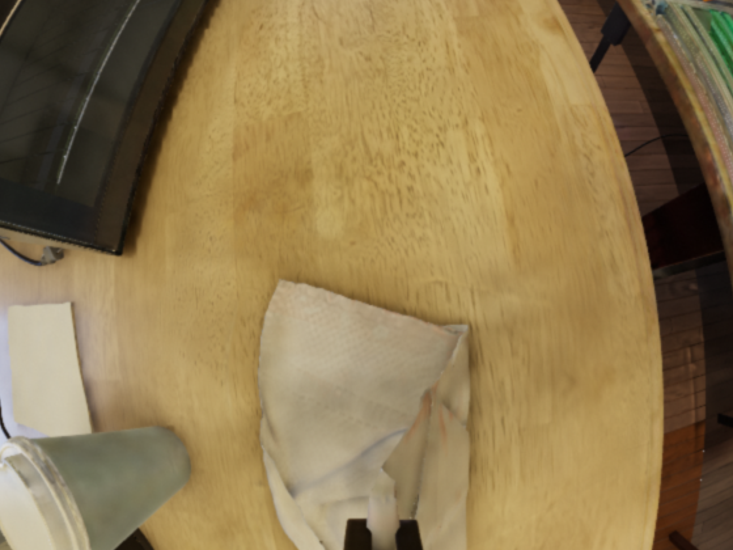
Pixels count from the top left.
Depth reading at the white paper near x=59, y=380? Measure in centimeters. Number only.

28.1

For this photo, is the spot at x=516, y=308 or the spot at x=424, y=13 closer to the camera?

spot at x=516, y=308

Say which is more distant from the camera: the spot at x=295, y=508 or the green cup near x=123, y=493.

spot at x=295, y=508

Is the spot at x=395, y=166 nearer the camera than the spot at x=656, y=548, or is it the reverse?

spot at x=395, y=166

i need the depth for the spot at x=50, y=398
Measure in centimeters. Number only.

28.1

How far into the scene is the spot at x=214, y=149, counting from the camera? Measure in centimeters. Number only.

28.3

